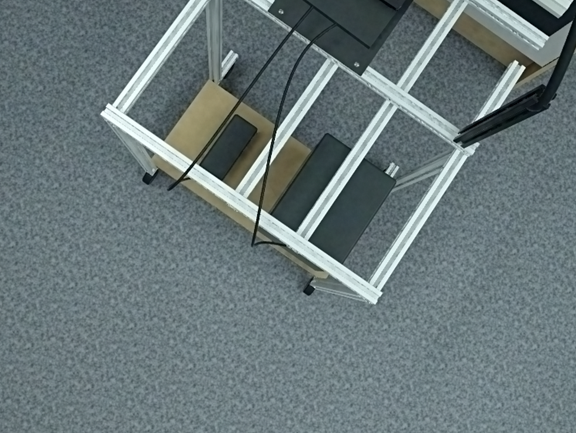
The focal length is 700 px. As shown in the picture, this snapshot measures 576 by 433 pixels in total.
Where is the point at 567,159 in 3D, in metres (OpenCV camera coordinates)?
(0.674, -0.137, 1.691)

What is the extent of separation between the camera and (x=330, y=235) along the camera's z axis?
4.163ft

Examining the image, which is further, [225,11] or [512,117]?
[225,11]

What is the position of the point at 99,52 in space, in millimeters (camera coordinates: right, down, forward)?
(-436, -377, 1599)

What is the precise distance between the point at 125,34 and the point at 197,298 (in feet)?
2.067

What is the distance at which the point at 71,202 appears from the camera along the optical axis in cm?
157.1

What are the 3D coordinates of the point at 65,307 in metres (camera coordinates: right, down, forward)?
(-0.495, 0.201, 1.554)

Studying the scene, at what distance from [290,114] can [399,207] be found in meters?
0.705

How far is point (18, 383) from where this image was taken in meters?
1.534

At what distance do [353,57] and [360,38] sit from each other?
0.094 ft

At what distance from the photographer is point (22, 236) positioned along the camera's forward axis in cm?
155.5

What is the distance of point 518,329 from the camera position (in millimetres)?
1651

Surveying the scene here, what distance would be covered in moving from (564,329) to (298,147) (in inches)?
30.03

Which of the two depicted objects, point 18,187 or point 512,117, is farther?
point 18,187

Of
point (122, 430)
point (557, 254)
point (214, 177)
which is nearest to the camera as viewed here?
point (214, 177)

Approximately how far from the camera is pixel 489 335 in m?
1.644

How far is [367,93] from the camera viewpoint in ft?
5.428

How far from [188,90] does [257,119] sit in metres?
0.199

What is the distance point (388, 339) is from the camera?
5.314ft

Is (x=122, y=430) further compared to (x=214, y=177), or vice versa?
(x=122, y=430)

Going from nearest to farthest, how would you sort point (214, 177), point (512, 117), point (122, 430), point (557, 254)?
1. point (512, 117)
2. point (214, 177)
3. point (122, 430)
4. point (557, 254)

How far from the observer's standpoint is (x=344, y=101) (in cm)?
164.8

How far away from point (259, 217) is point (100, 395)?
0.792 meters
